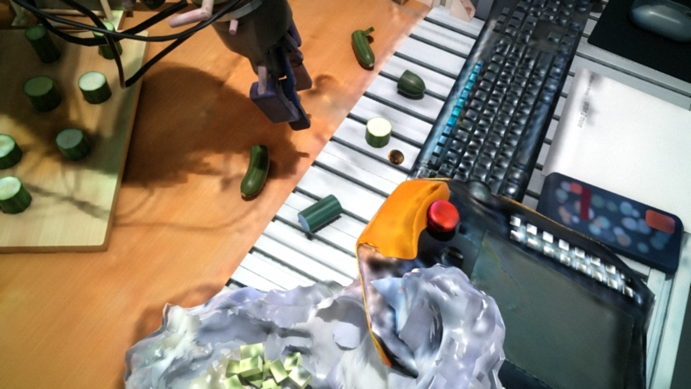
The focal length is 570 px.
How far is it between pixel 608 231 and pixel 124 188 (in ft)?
1.827

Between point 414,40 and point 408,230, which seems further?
point 414,40

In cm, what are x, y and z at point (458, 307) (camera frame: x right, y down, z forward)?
(8.6, 8.6, 43.4)

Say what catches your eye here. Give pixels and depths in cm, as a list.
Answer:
- green cucumber (249, 182): 64.4 cm

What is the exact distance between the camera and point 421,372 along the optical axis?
45.5cm

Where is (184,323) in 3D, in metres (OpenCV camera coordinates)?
(-0.149, 0.120, 0.530)

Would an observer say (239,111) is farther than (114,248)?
Yes

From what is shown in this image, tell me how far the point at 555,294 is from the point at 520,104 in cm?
29.0

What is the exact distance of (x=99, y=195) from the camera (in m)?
0.632

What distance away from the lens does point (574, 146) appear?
729 mm

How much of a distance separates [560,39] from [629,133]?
16.9 centimetres

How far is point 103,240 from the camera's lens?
23.73 inches

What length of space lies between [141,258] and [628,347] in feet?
1.637

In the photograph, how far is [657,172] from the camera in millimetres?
712

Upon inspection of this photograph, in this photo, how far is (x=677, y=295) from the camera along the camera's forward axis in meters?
0.624

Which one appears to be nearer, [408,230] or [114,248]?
[408,230]

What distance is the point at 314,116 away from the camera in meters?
0.732

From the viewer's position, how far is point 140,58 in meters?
0.750
